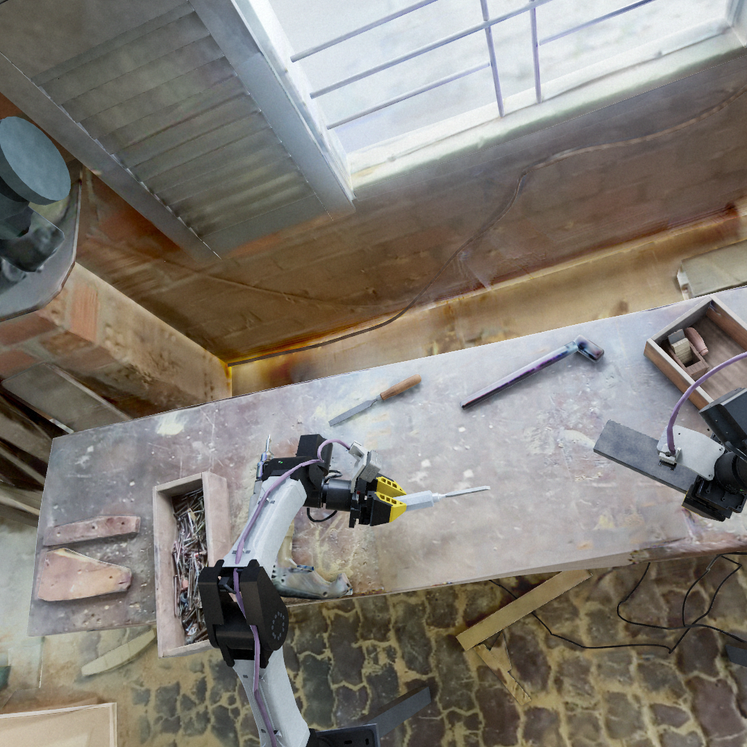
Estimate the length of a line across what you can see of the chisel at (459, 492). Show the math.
Real size ~ 15.5 cm
Endpoints: (406, 503), (489, 486)
Apparent size = sqrt((489 - 406)**2 + (503 - 486)**2) = 85 px
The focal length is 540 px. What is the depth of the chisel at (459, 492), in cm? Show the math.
Depth = focal length * real size / apparent size = 540 * 15.5 / 85 = 98.5 cm
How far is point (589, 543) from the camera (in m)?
0.944
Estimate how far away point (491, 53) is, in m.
1.192
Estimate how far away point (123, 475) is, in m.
1.273
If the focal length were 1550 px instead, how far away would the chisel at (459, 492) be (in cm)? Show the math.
Depth = focal length * real size / apparent size = 1550 * 15.5 / 85 = 282.6 cm
